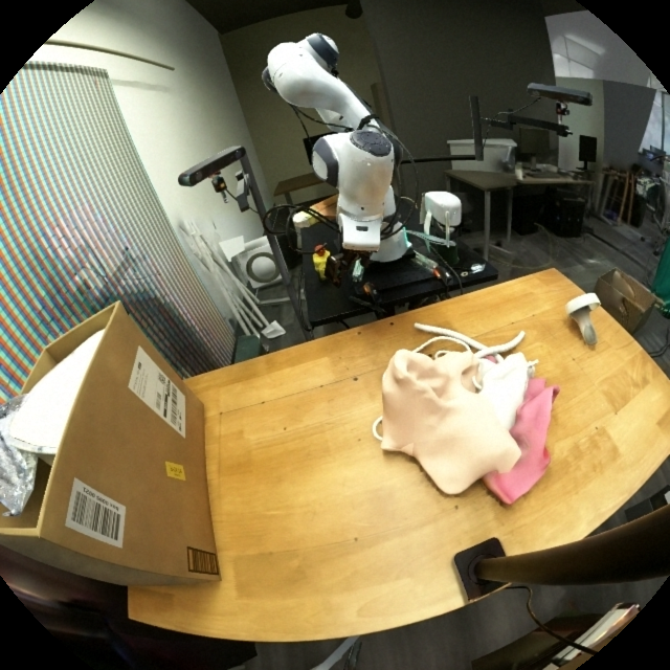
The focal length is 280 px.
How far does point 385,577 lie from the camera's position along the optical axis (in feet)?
0.929

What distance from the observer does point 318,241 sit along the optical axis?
1.238 metres

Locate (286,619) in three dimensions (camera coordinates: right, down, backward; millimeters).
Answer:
(-69, 401, -253)

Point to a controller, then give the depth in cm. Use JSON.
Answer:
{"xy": [577, 305], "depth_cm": 44.2}

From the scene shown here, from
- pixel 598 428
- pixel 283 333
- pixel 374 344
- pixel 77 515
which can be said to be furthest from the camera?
pixel 283 333

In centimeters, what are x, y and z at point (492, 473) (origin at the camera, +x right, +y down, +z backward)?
(22.5, 19.8, -32.9)

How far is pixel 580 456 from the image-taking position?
311 millimetres

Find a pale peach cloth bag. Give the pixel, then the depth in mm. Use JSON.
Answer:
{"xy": [462, 432], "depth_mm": 344}

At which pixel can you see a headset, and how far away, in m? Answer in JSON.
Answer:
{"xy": [442, 204], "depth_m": 0.704}

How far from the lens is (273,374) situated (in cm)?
61.6

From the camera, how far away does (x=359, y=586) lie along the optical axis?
0.918ft

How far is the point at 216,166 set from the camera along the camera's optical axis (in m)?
0.480

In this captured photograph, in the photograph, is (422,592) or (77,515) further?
(422,592)

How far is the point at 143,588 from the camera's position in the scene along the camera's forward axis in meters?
0.281

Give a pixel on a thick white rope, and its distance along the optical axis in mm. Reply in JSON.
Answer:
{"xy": [494, 350], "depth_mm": 487}

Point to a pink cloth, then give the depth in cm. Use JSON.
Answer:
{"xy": [536, 419], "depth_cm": 32.5}

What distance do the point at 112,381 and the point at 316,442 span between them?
13.52 inches

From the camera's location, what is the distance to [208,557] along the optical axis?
0.312m

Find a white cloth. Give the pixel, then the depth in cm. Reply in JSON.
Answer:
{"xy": [501, 376], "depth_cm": 39.3}

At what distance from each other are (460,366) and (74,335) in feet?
2.280

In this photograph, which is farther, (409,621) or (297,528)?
(297,528)

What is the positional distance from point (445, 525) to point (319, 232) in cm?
127.9

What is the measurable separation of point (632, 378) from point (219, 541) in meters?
0.854
